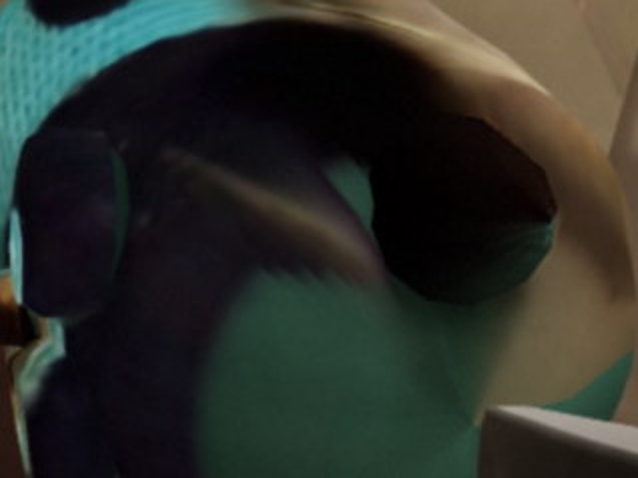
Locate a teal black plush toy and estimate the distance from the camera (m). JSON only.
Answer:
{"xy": [320, 167], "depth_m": 0.190}

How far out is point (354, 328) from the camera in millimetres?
187

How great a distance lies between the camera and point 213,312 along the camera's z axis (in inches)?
7.43

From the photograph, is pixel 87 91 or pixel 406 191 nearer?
pixel 406 191

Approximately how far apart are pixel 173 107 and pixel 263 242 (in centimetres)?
3.2

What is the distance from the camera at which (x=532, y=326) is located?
196mm

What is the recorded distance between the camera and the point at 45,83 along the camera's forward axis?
0.776 feet

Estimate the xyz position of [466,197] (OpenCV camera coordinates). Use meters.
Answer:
(0.019, -0.005, 0.174)

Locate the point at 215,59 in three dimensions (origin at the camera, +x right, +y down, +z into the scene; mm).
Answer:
(-17, -29, 210)

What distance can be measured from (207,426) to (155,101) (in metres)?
0.054

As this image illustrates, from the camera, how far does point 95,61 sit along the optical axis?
22.9 centimetres

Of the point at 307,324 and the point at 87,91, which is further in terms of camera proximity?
the point at 87,91

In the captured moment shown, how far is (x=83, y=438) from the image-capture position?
20.9 cm

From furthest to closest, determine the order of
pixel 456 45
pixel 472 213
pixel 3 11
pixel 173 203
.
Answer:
pixel 3 11 > pixel 456 45 > pixel 173 203 > pixel 472 213

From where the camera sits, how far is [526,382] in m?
0.200

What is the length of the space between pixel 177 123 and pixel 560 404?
0.073 meters

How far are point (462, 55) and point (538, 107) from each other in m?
0.014

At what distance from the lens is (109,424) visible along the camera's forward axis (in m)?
0.204
